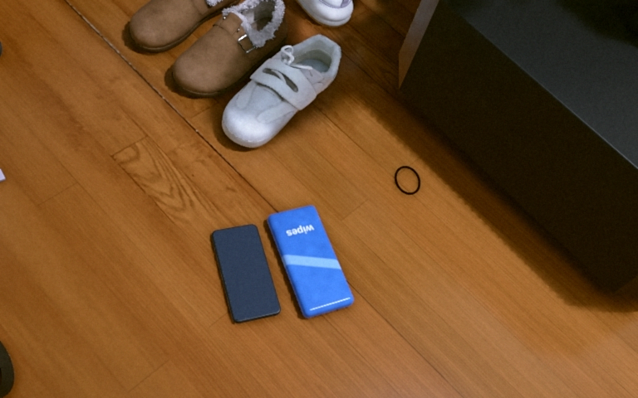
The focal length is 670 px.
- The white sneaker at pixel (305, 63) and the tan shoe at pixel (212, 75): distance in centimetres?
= 17.8
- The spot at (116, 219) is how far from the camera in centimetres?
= 97.1
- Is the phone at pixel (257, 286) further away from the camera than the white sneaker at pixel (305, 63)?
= no
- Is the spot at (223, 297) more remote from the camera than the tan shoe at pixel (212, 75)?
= no
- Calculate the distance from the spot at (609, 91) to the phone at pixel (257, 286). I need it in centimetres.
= 57.8
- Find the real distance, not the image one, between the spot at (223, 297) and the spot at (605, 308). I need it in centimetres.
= 60.2
